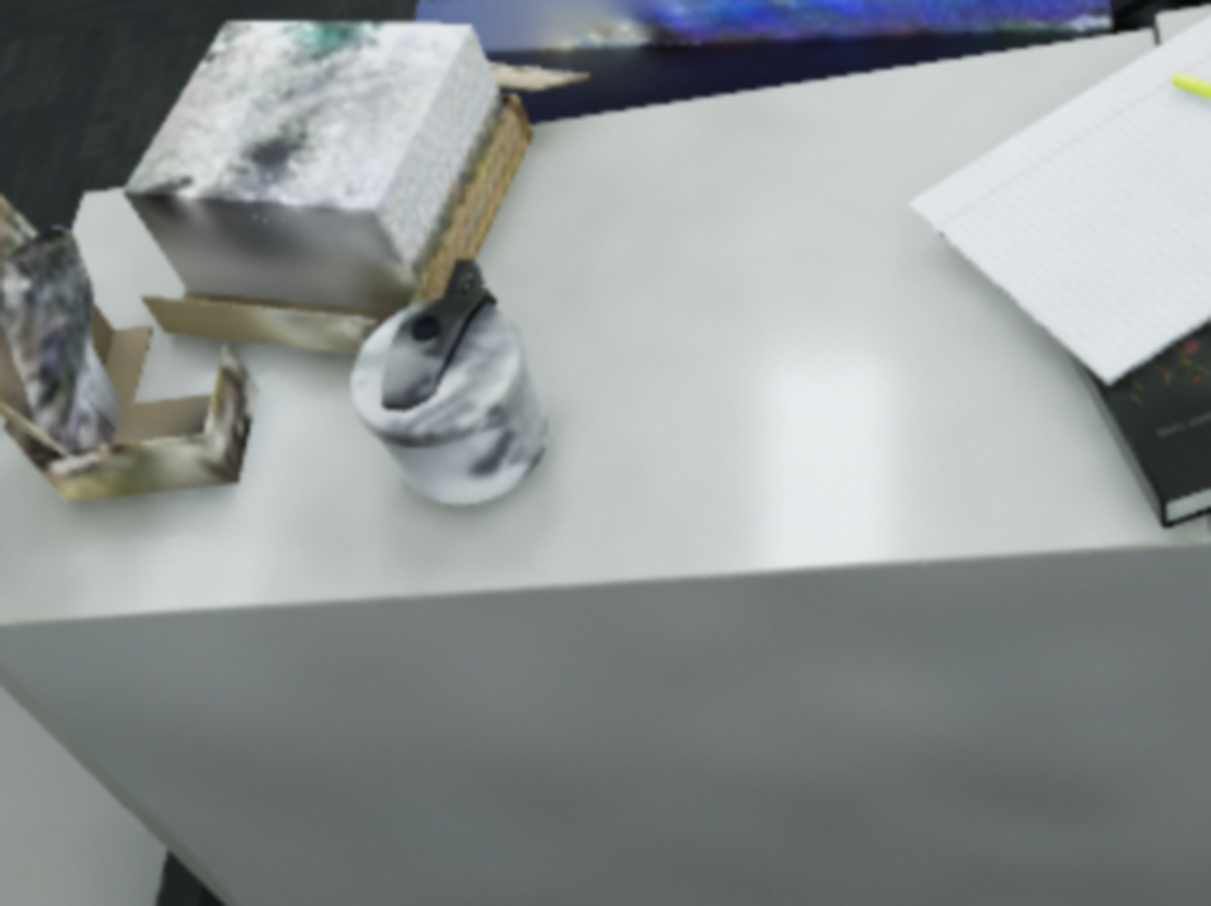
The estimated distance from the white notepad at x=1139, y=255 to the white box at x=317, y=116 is 0.6 metres.
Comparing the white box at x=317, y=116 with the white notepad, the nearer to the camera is the white notepad.
